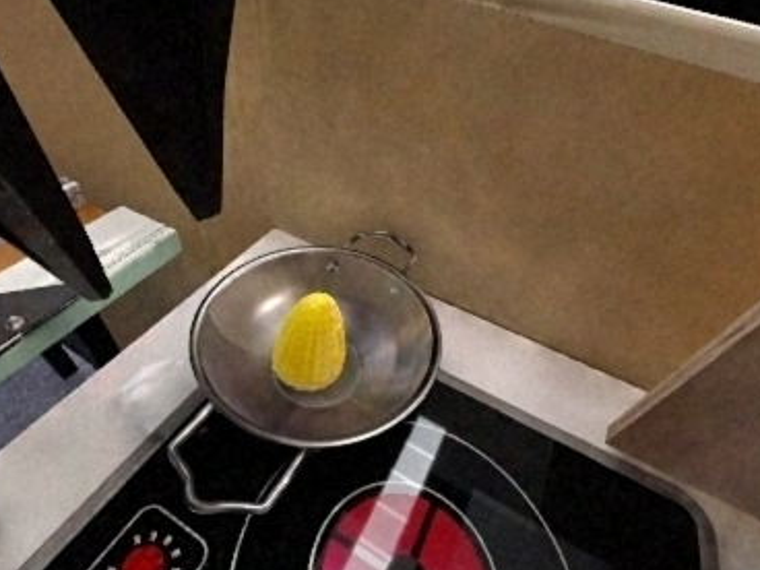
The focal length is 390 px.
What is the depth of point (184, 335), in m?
0.185
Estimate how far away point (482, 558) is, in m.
0.126
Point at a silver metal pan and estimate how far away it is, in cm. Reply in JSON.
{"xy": [376, 296], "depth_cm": 18.4}
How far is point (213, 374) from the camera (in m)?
0.145
